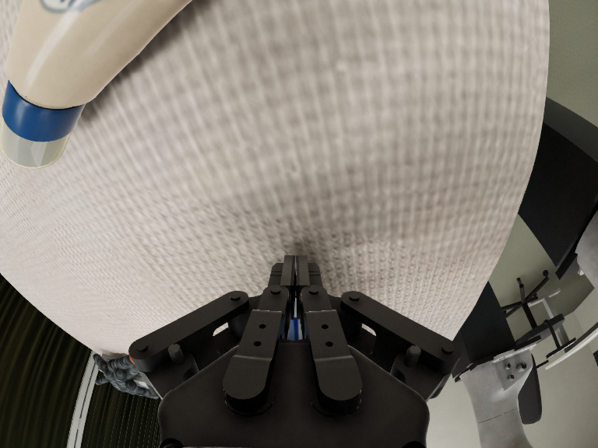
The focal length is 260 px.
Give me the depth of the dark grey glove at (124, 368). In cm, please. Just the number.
35.5
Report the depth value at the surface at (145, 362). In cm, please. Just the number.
7.2
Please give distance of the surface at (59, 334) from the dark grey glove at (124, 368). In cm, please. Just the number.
54.9
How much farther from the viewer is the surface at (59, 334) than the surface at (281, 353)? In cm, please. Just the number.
47.8
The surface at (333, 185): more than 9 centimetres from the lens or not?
yes
